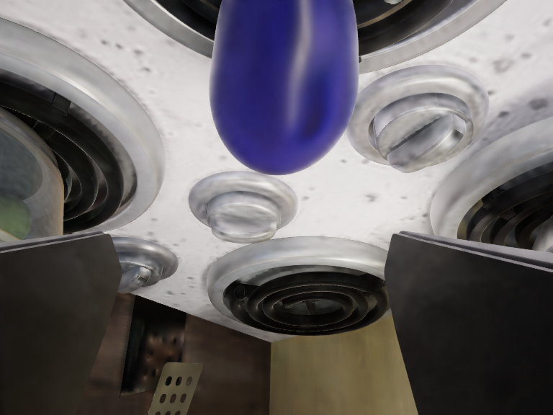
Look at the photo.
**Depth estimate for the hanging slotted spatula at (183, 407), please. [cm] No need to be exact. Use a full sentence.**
The camera sees the hanging slotted spatula at (183, 407) at a depth of 29 centimetres.

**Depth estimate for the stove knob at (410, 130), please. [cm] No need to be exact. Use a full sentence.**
The camera sees the stove knob at (410, 130) at a depth of 18 centimetres.

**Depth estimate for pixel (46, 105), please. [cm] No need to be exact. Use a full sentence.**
The camera sees pixel (46, 105) at a depth of 17 centimetres.

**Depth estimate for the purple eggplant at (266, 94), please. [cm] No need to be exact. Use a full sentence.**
The camera sees the purple eggplant at (266, 94) at a depth of 11 centimetres.

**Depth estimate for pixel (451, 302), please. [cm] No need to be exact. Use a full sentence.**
The camera sees pixel (451, 302) at a depth of 6 centimetres.

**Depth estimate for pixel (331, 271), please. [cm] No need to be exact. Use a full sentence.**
The camera sees pixel (331, 271) at a depth of 29 centimetres.

